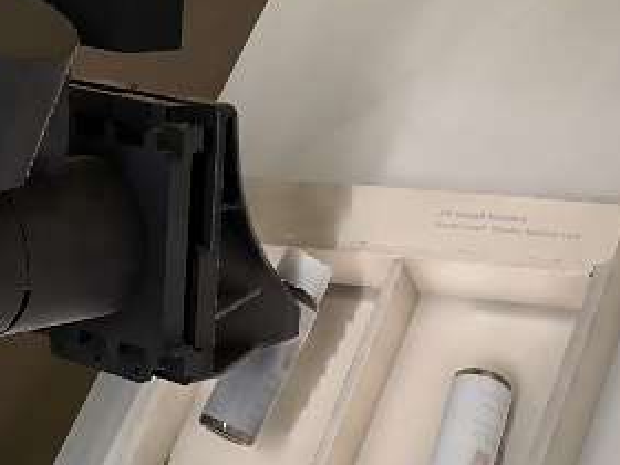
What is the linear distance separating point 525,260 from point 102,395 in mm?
208

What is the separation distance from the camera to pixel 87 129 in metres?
0.76

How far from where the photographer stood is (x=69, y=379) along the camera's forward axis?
193.6 cm

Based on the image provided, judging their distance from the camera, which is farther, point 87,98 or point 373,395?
point 373,395

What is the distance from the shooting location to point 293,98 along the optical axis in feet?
3.24

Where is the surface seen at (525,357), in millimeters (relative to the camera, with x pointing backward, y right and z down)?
(-849, 85, 49)

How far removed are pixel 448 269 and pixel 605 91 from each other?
11.4 cm

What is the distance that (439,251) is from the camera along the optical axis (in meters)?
0.86

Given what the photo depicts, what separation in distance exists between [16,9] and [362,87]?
329mm

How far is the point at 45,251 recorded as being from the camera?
0.70m

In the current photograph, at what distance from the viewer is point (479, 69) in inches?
37.46

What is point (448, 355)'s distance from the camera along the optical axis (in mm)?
865

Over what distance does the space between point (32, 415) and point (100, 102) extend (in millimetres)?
1209

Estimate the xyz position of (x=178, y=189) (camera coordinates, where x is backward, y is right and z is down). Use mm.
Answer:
(-731, -45, -15)

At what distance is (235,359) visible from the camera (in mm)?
782
